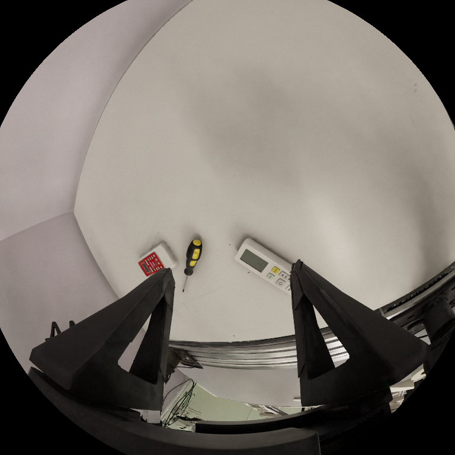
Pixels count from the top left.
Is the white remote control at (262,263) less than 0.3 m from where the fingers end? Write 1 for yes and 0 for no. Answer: 1
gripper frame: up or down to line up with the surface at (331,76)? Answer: up
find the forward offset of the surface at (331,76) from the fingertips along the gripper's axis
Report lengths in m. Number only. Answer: 0.141
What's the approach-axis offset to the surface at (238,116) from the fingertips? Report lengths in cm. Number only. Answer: 18.2
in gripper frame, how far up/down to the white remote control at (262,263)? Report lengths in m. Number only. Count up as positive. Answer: -0.093
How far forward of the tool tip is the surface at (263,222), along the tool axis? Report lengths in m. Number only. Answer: 0.143
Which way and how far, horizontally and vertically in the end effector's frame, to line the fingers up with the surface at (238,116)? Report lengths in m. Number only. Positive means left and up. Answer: -0.013, 0.099
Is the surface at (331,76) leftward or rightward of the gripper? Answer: right
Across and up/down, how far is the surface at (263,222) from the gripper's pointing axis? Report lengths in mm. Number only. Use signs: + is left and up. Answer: -48, -43
